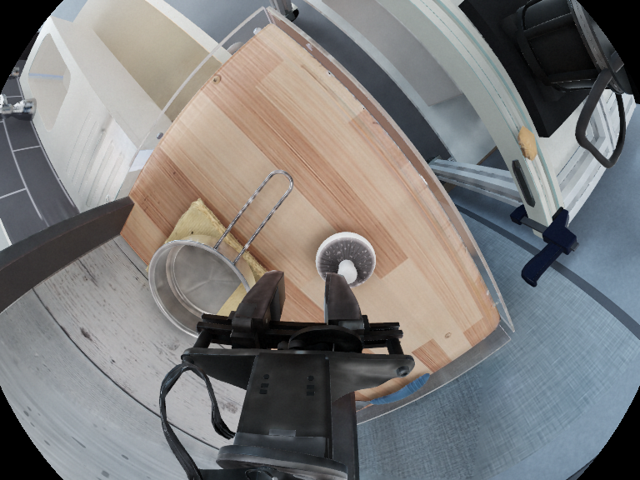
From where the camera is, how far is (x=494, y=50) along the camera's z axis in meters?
0.130

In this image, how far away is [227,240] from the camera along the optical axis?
189 mm

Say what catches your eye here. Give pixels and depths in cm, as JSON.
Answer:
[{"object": "toy mushroom", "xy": [360, 267], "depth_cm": 17.6}, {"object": "silver metal pot", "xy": [202, 287], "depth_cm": 20.3}, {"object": "off-white cupboard", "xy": [188, 27], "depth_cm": 18.2}]

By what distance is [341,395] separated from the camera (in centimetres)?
9.4

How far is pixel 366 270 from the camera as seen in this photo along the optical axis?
17.8 centimetres

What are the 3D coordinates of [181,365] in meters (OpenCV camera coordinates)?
(-0.044, 0.040, 0.061)

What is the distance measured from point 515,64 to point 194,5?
93.4 cm

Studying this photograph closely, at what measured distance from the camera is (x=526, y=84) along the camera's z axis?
12.8 centimetres

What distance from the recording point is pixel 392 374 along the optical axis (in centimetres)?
8.9

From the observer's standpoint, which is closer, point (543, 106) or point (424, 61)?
point (543, 106)

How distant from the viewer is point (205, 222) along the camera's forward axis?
182 millimetres

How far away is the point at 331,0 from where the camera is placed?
1.056 ft

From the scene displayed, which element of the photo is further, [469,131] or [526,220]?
[469,131]

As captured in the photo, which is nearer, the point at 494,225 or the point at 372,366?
the point at 372,366

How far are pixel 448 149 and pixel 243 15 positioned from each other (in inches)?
28.32

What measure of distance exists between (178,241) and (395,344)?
155 mm

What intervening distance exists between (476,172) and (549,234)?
0.261 m

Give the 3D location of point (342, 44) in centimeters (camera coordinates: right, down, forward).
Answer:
(6.4, -56.2, 53.7)
